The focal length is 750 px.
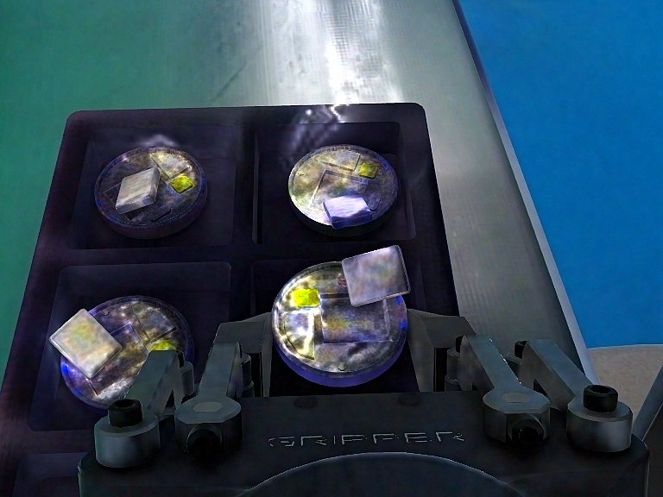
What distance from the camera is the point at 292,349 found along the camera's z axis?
225 mm

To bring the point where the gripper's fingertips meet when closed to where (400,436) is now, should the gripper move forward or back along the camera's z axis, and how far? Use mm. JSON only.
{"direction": "back", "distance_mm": 111}

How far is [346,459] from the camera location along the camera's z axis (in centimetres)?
9.4

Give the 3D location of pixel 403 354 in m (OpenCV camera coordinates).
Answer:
(0.024, 0.036, 0.253)

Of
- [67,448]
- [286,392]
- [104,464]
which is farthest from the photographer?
[286,392]

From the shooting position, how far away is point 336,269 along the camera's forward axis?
24.3cm

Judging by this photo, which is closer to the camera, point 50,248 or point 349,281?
point 349,281

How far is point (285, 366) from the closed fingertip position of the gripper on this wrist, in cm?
2.7

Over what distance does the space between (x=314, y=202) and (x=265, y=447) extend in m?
0.170

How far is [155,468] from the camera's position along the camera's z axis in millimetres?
117

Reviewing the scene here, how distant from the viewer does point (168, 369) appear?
145mm

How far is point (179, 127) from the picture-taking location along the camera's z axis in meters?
0.293

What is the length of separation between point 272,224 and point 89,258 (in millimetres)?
69

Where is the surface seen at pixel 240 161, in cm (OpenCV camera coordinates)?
(-3.4, -3.3, 28.1)

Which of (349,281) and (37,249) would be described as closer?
(349,281)

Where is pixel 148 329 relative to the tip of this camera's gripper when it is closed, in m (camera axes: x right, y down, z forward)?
(-0.063, 0.004, 0.010)

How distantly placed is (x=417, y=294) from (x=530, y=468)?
0.485 ft

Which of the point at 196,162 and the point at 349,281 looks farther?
the point at 196,162

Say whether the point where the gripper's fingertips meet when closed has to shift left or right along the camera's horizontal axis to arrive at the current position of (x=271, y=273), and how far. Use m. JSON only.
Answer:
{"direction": "left", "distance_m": 0.023}

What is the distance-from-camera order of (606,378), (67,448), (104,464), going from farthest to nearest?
(606,378) → (67,448) → (104,464)

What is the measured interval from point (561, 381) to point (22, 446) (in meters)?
0.156

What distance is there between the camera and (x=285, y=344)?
8.88 inches

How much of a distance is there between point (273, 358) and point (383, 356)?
0.046 metres

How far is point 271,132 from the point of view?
0.974ft

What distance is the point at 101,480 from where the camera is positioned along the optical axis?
114mm

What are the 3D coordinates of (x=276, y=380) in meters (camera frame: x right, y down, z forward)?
(-0.018, 0.044, 0.247)
